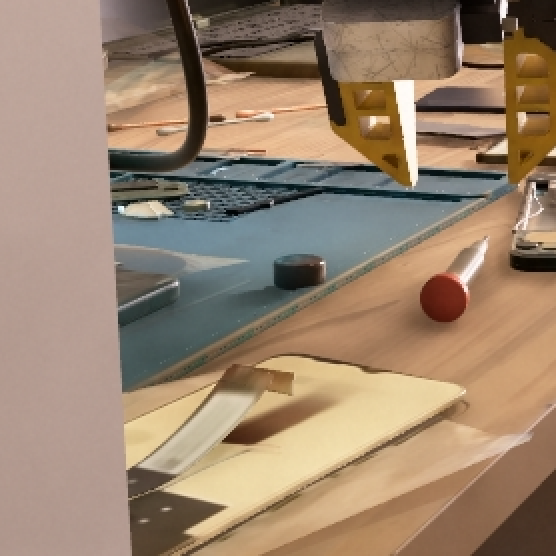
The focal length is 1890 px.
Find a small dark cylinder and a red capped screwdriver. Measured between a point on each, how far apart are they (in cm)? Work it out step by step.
Small dark cylinder: pixel (301, 265), depth ≈ 67.8 cm
Red capped screwdriver: pixel (449, 285), depth ≈ 63.9 cm
Gap across the image ≈ 5.1 cm
Depth gap = 67.8 − 63.9 = 3.9 cm
Distance = √(gap across the image² + depth gap²) = √(5.1² + 3.9²) = 6.4 cm
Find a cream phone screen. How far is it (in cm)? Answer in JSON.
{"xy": [243, 451], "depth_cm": 51.1}
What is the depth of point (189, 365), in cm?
59.6
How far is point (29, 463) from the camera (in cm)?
31.3
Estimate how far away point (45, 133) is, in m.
0.314
